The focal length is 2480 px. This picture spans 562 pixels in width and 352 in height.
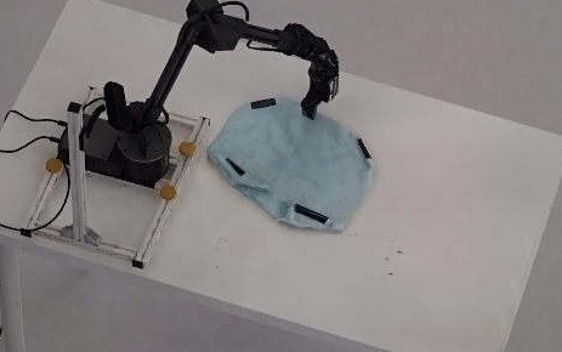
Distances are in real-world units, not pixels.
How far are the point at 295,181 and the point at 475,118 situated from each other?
1.212 feet

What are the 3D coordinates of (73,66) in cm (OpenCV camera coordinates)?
(-38.7, -20.5, 462.5)

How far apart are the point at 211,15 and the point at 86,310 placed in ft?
3.65

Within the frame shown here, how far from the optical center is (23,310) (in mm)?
5167

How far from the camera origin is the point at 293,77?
462.7 cm

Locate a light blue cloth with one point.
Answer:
(262, 160)

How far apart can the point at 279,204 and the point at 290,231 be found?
5.7cm

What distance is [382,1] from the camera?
18.752ft

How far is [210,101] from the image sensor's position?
458.5cm

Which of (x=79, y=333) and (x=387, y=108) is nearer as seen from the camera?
(x=387, y=108)

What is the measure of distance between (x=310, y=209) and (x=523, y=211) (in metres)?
0.39

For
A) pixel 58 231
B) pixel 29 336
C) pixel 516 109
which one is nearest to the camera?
pixel 58 231

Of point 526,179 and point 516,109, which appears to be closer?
point 526,179

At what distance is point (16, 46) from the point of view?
559.6 cm

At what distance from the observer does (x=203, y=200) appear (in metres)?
4.45

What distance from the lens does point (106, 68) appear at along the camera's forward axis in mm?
4624

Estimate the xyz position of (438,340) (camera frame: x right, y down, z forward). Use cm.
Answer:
(27.3, 28.4, 428.4)

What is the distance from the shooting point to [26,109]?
4.56m
